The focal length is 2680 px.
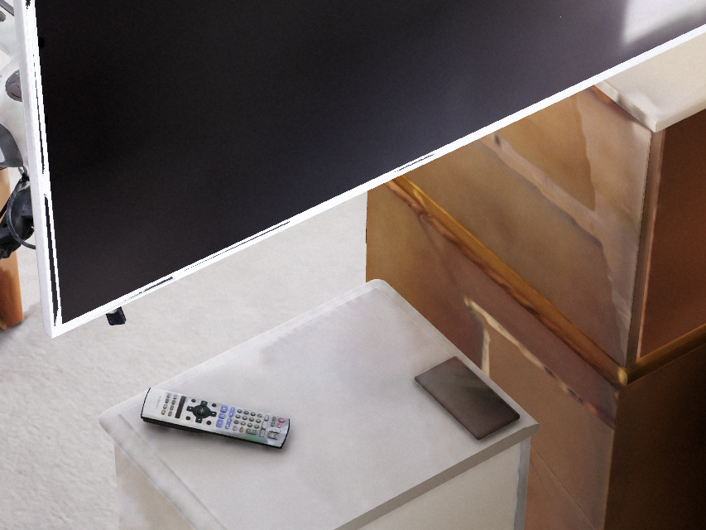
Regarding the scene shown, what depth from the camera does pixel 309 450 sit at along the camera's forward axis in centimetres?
345.8

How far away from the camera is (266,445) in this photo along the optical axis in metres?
3.453

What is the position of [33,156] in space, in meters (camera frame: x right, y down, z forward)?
(-0.308, -0.105, 2.581)

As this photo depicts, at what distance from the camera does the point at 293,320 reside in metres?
3.646

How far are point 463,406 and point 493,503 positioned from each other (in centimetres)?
14.8

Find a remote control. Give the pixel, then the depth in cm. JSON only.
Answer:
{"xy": [199, 421], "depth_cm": 345.5}

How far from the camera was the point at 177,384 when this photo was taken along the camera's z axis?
354.6cm

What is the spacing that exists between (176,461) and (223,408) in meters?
0.095

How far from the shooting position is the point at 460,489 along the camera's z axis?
349.4 centimetres

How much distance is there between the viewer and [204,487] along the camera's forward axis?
340.7 cm

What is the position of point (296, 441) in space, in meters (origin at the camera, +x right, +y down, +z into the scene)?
(-0.073, 0.229, 3.469)

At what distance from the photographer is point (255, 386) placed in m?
3.543

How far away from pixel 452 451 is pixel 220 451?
0.982ft

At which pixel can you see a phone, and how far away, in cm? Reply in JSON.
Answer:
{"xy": [480, 411], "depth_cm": 350.2}

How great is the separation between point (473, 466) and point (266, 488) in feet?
0.903

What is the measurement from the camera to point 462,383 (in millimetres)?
3540
